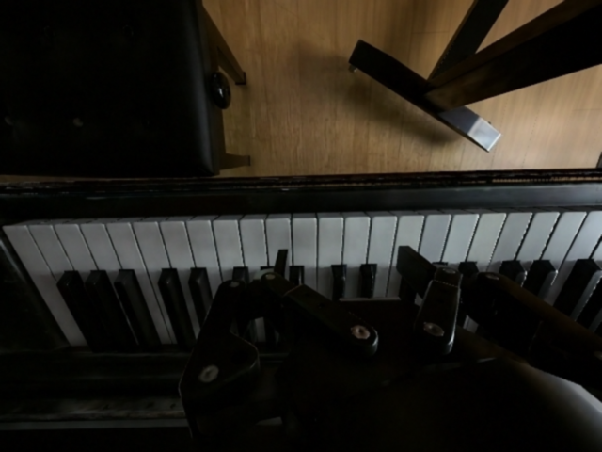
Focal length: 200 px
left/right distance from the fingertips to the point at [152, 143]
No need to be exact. 32 centimetres left
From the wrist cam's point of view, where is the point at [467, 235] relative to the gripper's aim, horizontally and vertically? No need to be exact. 12 centimetres right, 1 centimetre up
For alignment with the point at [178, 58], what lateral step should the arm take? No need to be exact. 25 centimetres left
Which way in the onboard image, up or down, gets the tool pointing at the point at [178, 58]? up
